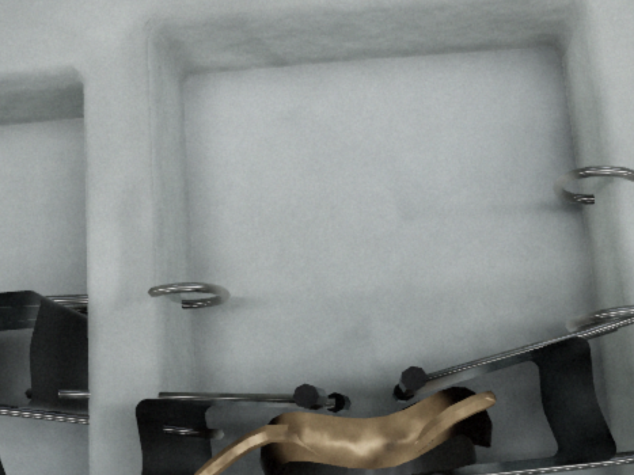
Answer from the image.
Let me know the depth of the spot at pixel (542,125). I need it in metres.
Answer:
0.187 m
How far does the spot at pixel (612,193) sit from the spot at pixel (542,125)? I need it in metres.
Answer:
0.034 m
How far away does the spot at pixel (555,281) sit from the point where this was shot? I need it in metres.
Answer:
0.178 m
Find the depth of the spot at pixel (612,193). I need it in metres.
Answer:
0.158 m
